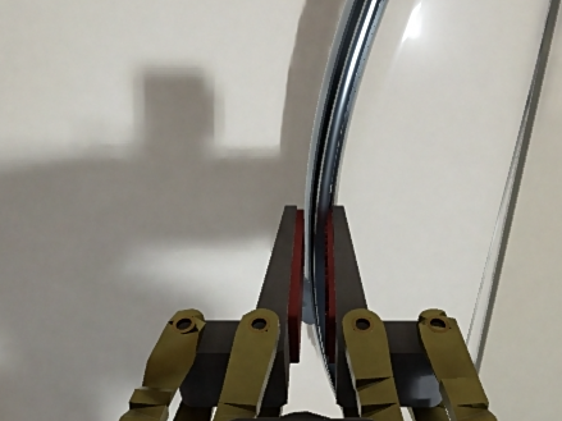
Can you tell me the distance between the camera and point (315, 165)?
16.3cm

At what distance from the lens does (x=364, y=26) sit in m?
0.127

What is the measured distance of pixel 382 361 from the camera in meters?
0.101

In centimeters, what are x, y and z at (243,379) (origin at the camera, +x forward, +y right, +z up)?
(10.1, -0.6, -3.8)

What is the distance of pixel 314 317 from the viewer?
7.82 inches

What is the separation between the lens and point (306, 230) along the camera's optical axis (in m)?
0.178

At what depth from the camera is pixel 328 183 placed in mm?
155

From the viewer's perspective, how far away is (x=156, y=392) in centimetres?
10.1

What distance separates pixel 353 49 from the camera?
131mm

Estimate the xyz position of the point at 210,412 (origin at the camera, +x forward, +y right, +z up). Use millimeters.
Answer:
(128, -17, -57)

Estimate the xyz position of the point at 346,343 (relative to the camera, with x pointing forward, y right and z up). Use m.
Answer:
(0.107, 0.019, -0.033)

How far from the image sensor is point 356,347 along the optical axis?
0.105 meters
